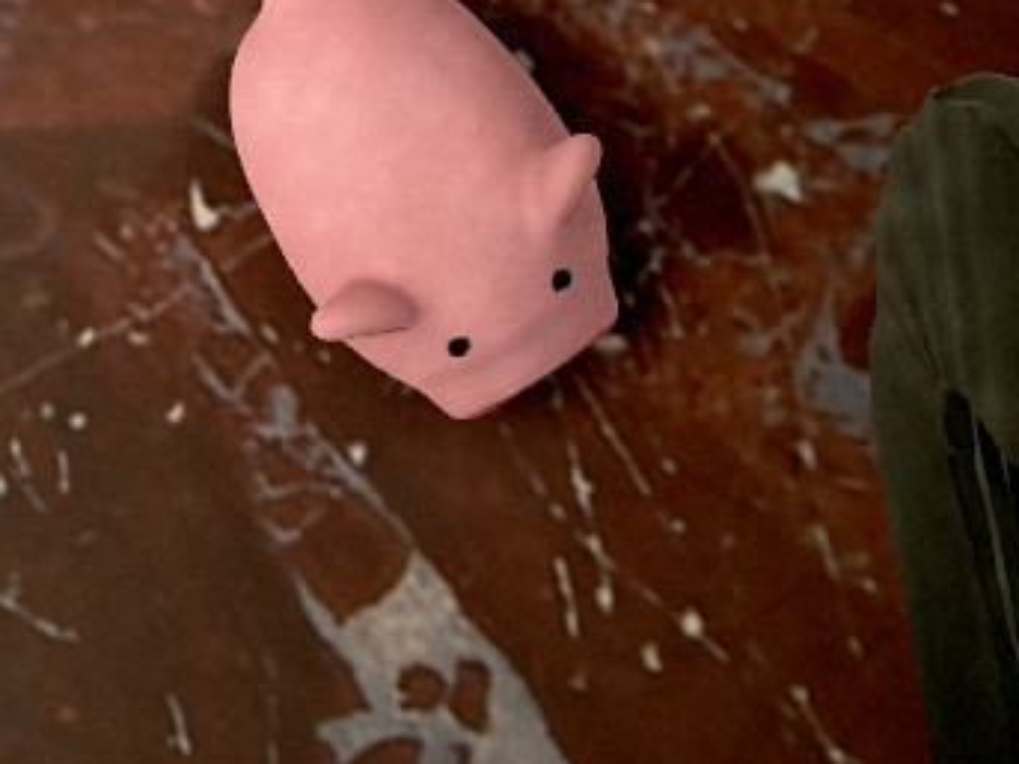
Operator: Does the pink toy measure less than 0.02 metres from side to side?
Robot: no
Operator: Whats the length of the pink toy
Robot: 0.045 metres
